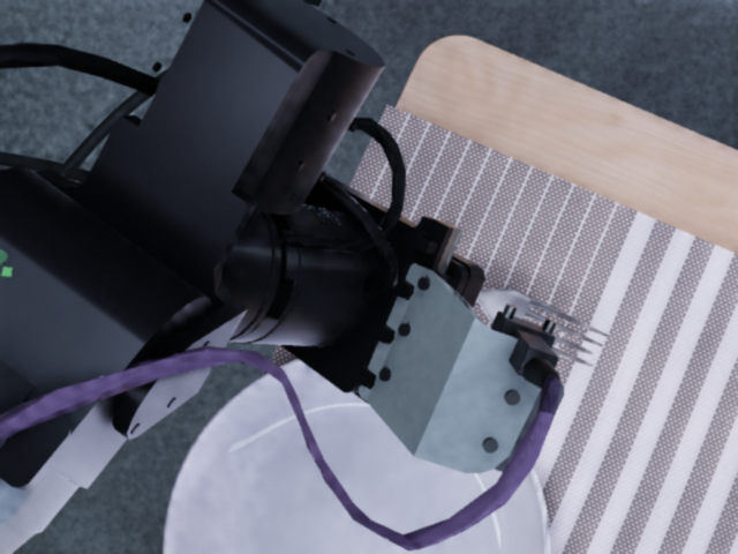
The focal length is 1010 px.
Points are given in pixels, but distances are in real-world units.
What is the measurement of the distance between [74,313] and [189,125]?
0.07 meters

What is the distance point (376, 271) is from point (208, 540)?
0.23 m

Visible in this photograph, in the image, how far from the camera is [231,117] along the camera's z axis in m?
0.30

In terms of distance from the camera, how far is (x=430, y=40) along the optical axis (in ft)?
3.93

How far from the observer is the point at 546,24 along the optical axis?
119.2 cm

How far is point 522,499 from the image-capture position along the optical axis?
52.8cm

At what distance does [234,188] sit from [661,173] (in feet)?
1.07

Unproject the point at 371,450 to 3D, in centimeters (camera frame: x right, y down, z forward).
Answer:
(0.2, 9.4, 54.5)

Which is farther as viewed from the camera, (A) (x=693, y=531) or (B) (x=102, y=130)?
(B) (x=102, y=130)

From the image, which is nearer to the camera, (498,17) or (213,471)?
(213,471)

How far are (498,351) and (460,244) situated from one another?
0.20 m

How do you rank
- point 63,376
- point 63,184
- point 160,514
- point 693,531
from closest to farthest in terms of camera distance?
point 63,376 < point 63,184 < point 693,531 < point 160,514

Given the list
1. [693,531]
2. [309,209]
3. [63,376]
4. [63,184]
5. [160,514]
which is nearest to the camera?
[63,376]

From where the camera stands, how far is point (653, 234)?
0.55 meters

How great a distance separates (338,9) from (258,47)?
952 mm

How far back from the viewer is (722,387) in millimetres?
542

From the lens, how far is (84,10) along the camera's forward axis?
1227mm

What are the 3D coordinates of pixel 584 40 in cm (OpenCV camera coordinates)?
(25.4, -27.8, 118.7)

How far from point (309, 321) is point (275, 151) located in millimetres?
88

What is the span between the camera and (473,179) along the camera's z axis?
0.56m

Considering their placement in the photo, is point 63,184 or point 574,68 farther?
point 574,68

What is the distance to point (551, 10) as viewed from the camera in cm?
119.4

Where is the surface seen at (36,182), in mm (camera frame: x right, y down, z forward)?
(-95, -27, 288)
